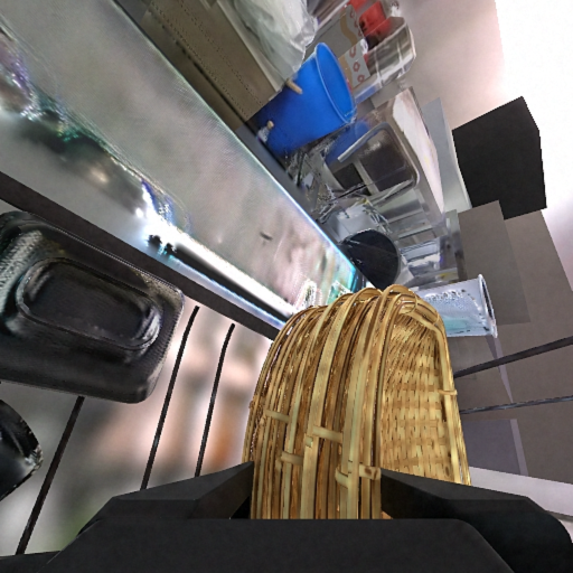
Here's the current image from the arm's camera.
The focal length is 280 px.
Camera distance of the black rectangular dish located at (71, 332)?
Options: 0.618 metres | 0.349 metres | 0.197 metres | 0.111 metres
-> 0.111 metres
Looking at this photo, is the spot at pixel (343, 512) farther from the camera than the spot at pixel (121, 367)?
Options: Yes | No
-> No
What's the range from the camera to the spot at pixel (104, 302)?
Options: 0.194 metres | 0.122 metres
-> 0.122 metres
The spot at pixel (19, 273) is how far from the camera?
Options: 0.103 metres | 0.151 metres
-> 0.103 metres
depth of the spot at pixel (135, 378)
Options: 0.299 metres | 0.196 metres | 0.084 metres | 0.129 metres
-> 0.129 metres
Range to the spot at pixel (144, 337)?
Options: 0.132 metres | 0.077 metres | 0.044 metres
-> 0.132 metres
